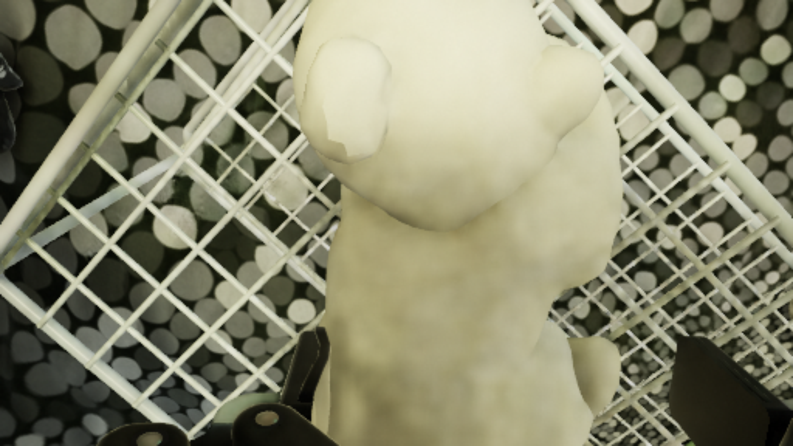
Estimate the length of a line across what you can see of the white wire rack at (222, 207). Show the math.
True span ≈ 10.2 cm
Edge pixels: (80, 109), (315, 272)
Span in the image = √((315 − 80)² + (272 − 109)²) = 286 px
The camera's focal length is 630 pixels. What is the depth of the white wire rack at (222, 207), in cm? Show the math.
Depth = focal length × true span / span in the image = 630 × 10.2 / 286 = 22.5 cm
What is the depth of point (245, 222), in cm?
45.5
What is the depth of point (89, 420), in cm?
71.2
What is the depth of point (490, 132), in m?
0.148
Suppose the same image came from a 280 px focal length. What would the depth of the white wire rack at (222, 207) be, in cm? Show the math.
Depth = focal length × true span / span in the image = 280 × 10.2 / 286 = 10.0 cm
